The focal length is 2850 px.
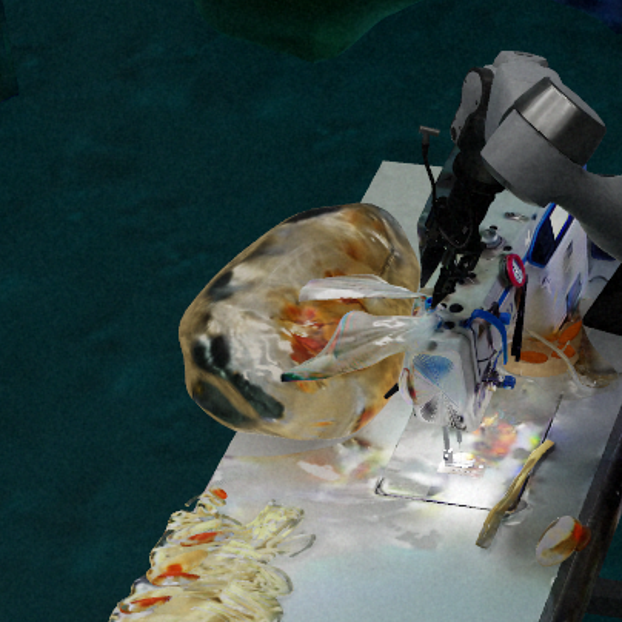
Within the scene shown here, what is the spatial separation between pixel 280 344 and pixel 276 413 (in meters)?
0.096

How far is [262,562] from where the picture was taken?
347.4 centimetres

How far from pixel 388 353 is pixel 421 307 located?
2.99 inches

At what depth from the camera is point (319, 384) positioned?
3.579 meters

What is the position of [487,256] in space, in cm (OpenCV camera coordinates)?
(21.9, -6.8, 355.9)

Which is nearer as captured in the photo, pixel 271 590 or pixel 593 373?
pixel 271 590

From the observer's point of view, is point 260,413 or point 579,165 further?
point 260,413

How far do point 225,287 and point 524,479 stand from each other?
1.557 feet

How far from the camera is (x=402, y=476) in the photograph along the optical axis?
359.0cm

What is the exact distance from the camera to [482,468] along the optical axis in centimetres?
358.5

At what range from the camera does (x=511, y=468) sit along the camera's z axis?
11.744 feet

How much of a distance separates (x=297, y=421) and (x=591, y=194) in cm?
76.1

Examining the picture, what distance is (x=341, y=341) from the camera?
11.448 feet

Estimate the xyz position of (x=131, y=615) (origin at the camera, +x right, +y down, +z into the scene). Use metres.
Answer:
(-0.215, 0.364, 3.405)

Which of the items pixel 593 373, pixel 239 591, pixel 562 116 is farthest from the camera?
pixel 593 373

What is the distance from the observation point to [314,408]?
3565 mm

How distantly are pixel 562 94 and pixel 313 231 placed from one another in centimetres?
92.6

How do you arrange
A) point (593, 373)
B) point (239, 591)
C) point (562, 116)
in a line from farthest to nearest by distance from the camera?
point (593, 373), point (239, 591), point (562, 116)

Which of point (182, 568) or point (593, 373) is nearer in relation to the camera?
point (182, 568)

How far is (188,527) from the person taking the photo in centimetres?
350.5

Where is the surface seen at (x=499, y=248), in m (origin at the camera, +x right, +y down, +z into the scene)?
(0.235, -0.078, 3.570)

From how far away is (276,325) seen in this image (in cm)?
362.3

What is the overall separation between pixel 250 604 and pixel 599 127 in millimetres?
838
